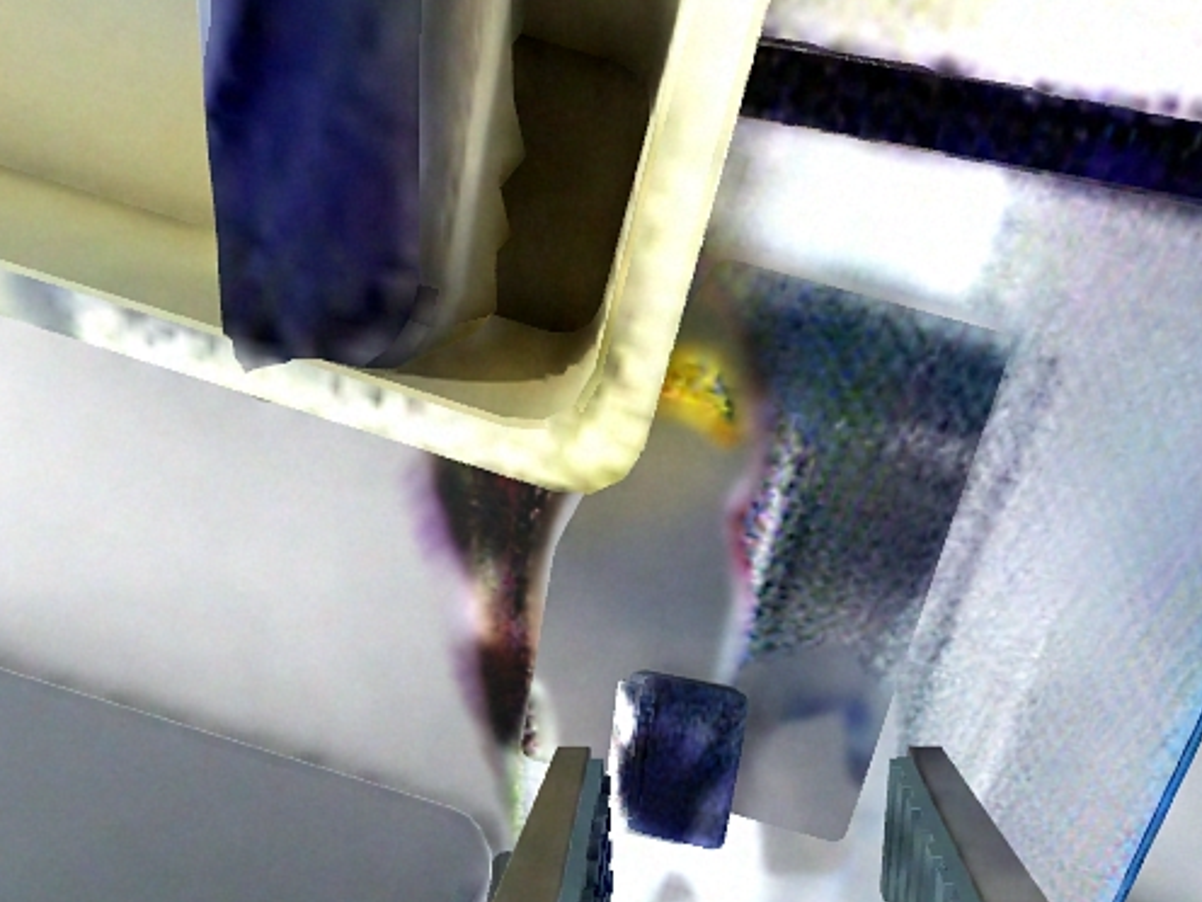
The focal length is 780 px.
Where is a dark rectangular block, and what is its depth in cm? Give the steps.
Position in the image: (696, 760)
Endpoints: (611, 748), (736, 770)
Size in pixels = √((736 − 611)² + (770 − 748)²) = 127 px
Physical size ≈ 2.8 cm
Depth = focal length × physical size ÷ size in pixels = 780 × 2.8 ÷ 127 = 17.2 cm
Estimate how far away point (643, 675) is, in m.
0.17
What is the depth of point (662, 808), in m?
0.17
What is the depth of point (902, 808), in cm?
10.3
